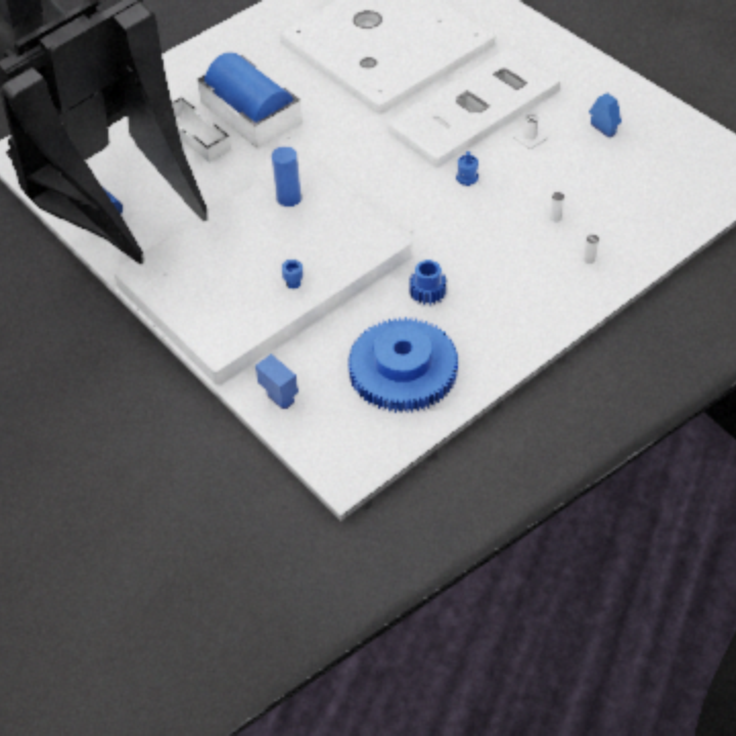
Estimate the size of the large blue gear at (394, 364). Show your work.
Actual size ≈ 6.2 cm
Edge pixels: (348, 364), (457, 364)
Size in pixels = 457 - 348 = 109 px
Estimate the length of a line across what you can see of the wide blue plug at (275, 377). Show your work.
Actual size ≈ 3.1 cm
Edge pixels: (263, 360), (294, 403)
Size in pixels = sqrt((294 - 263)^2 + (403 - 360)^2) = 53 px
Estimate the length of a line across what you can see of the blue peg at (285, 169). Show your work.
Actual size ≈ 3.8 cm
Edge pixels: (283, 147), (289, 206)
Size in pixels = sqrt((289 - 283)^2 + (206 - 147)^2) = 59 px
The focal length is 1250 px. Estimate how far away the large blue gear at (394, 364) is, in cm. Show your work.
Depth = focal length * actual size / size in pixels = 1250 * 6.2 / 109 = 71.1 cm
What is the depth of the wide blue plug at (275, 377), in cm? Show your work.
Depth = focal length * actual size / size in pixels = 1250 * 3.1 / 53 = 73.1 cm
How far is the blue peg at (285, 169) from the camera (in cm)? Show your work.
Depth = focal length * actual size / size in pixels = 1250 * 3.8 / 59 = 80.5 cm
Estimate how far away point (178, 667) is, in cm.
61.8
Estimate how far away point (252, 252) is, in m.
0.762
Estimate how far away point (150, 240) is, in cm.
79.2
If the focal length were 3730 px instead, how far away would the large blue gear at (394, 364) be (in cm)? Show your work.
Depth = focal length * actual size / size in pixels = 3730 * 6.2 / 109 = 212.2 cm
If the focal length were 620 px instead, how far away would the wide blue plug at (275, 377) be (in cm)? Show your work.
Depth = focal length * actual size / size in pixels = 620 * 3.1 / 53 = 36.3 cm
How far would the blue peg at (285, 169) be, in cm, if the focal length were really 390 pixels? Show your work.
Depth = focal length * actual size / size in pixels = 390 * 3.8 / 59 = 25.1 cm
